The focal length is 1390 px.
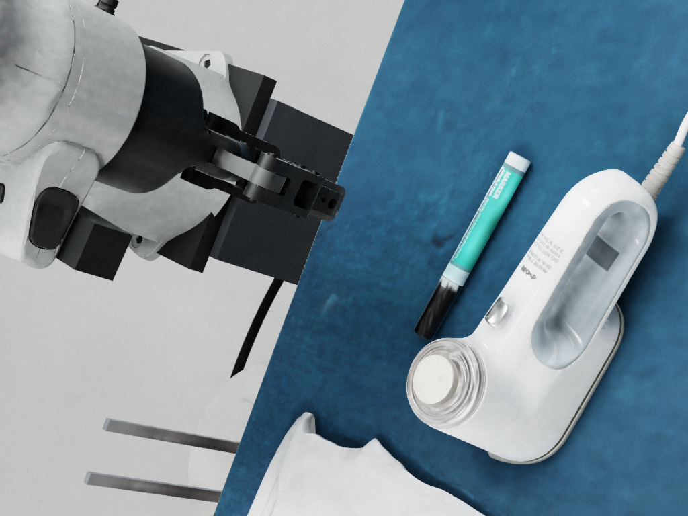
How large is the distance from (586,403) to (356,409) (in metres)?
0.192

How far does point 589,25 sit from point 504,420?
288mm

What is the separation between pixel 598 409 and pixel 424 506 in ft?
0.458

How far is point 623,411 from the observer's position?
86.3 cm

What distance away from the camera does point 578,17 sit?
0.955 metres

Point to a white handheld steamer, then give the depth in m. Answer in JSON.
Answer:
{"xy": [512, 367], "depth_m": 0.837}

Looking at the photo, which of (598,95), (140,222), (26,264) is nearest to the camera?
(26,264)

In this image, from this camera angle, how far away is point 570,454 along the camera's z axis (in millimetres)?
881

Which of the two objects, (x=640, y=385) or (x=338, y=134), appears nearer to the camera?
(x=640, y=385)

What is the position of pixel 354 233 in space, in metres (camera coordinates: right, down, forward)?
(0.008, -0.019, 1.045)

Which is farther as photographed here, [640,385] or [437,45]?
[437,45]

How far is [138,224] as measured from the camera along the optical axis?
1135 millimetres

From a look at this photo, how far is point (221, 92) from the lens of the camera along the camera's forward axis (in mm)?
1142

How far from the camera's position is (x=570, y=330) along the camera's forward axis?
0.861 m

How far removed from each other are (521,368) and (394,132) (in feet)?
0.882

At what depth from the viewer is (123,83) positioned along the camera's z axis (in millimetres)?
663

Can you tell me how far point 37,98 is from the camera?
0.633m

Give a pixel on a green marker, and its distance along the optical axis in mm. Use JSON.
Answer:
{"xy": [508, 168], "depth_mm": 944}

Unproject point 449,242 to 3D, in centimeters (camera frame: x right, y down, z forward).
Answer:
(7.5, -1.1, 98.4)
